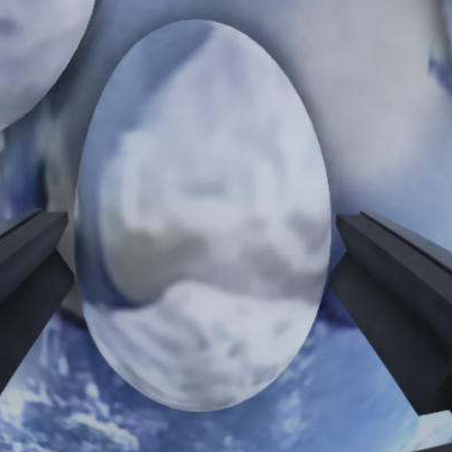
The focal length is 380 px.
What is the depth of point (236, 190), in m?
0.092
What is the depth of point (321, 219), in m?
0.101
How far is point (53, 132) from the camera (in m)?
0.107
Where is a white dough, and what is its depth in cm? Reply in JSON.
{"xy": [191, 156], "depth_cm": 8.9}
